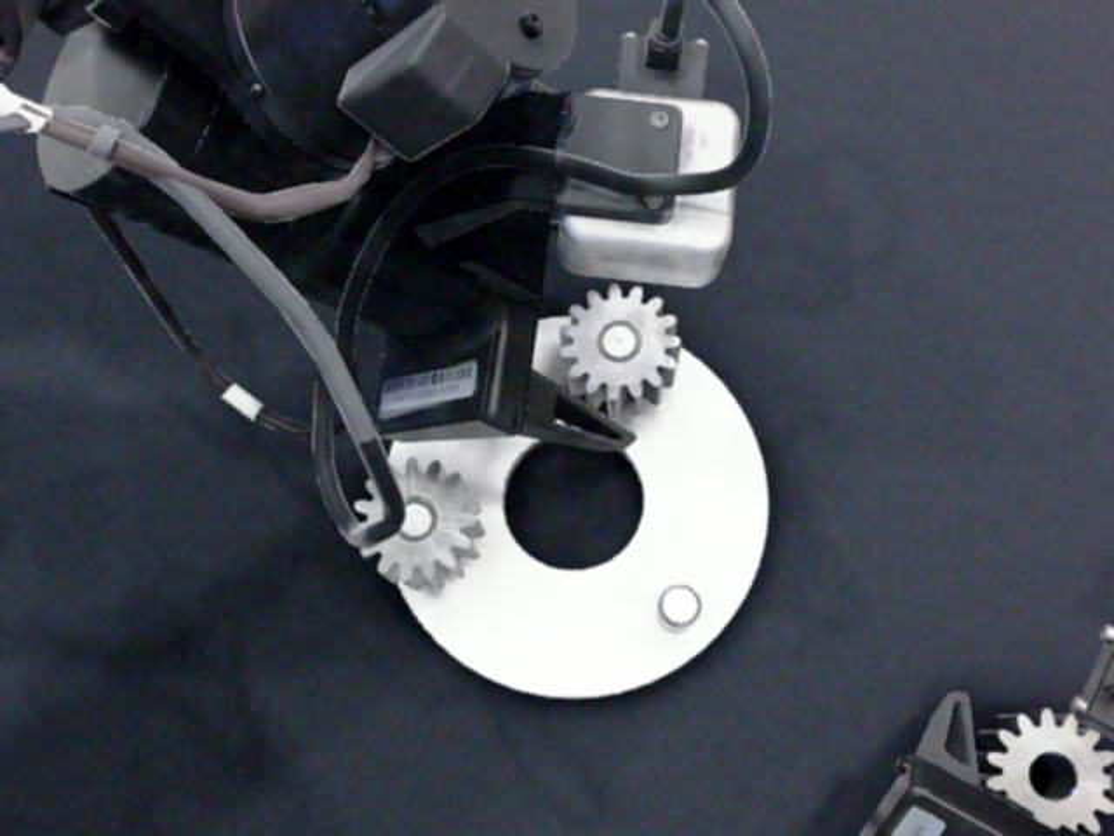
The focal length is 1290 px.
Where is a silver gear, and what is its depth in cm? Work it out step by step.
Position in the image: (651, 368)
Opposite edges: (559, 350), (680, 350)
Span in pixels = 680 - 559 = 121 px
Actual span: about 4.2 cm
Depth = focal length * actual span / span in pixels = 1290 * 4.2 / 121 = 44.8 cm
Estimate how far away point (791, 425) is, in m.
0.467
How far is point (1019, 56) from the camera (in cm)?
49.9
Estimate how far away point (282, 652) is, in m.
0.456
